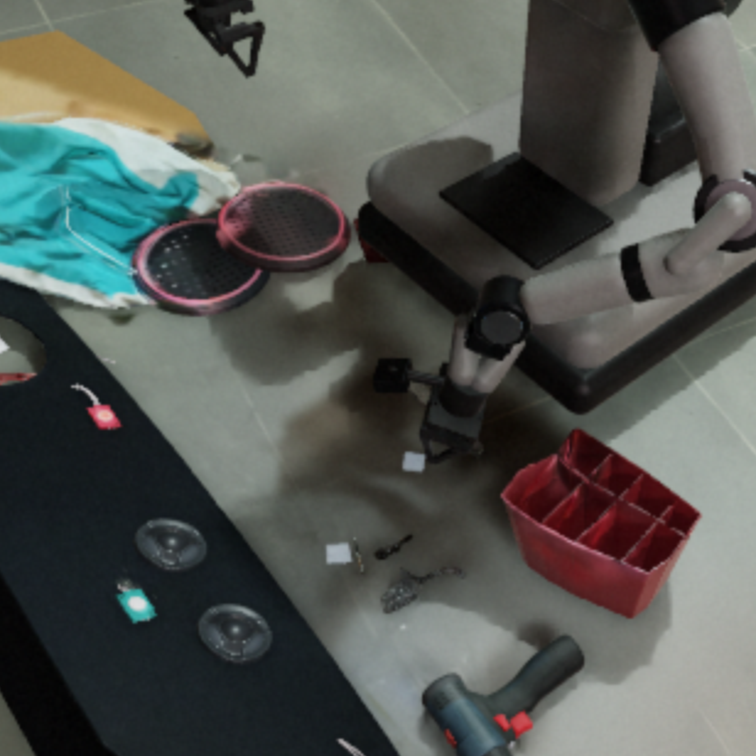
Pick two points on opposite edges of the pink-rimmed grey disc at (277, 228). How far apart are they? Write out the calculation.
True size ≈ 20.4 cm
Edge pixels: (216, 228), (350, 228)
Size in pixels = 350 - 216 = 134 px
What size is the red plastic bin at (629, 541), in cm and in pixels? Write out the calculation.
True size ≈ 21.7 cm
Edge pixels: (516, 473), (669, 572)
Size in pixels = sqrt((669 - 516)^2 + (572 - 473)^2) = 182 px
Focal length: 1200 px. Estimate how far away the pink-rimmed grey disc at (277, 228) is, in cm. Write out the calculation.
Depth = focal length * true size / size in pixels = 1200 * 20.4 / 134 = 182.7 cm
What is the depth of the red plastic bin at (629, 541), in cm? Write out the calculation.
Depth = focal length * true size / size in pixels = 1200 * 21.7 / 182 = 143.1 cm
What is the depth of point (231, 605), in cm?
139.2
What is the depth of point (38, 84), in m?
2.098
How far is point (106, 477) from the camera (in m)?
1.492
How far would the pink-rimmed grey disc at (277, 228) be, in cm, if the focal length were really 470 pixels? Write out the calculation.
Depth = focal length * true size / size in pixels = 470 * 20.4 / 134 = 71.6 cm
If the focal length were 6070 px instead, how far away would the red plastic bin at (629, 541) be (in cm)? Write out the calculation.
Depth = focal length * true size / size in pixels = 6070 * 21.7 / 182 = 723.7 cm
